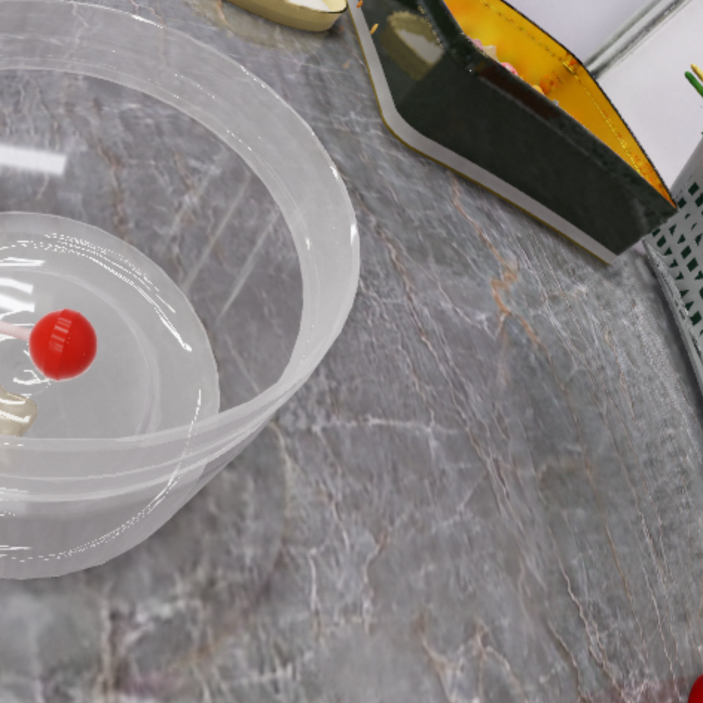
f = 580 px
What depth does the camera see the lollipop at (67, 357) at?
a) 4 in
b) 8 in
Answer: a
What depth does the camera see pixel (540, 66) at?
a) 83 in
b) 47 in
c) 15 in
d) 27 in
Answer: c
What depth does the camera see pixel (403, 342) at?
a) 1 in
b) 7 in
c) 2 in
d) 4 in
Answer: b
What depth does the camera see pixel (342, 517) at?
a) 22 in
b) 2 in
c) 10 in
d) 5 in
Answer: d
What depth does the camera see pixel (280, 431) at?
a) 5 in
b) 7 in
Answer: a
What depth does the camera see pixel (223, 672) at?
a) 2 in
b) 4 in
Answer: b
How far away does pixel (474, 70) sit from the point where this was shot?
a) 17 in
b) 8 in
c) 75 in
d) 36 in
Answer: b
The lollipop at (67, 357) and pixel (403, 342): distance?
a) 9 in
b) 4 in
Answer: b
